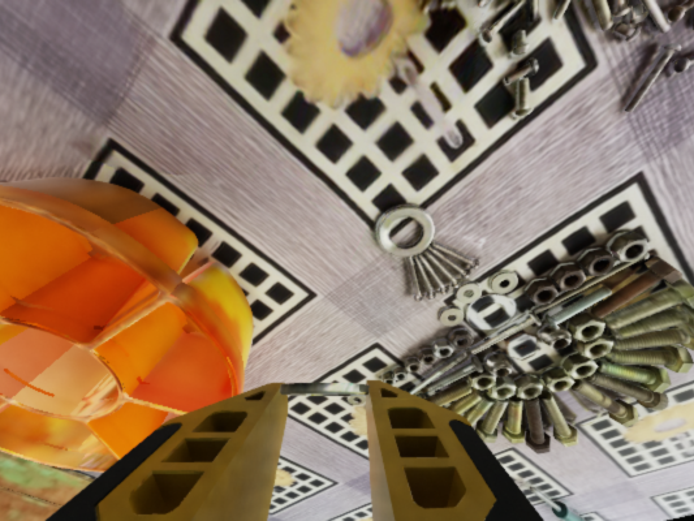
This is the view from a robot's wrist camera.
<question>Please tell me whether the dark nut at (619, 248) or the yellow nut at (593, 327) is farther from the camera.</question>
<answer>the yellow nut</answer>
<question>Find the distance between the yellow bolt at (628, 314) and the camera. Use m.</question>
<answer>0.170 m</answer>
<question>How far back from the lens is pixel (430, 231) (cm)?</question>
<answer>15.6 cm</answer>
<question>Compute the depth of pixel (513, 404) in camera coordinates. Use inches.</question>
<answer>8.7 in</answer>
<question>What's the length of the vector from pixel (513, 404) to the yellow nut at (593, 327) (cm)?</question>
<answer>8.4 cm</answer>
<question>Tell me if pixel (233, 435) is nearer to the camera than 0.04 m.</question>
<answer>no</answer>
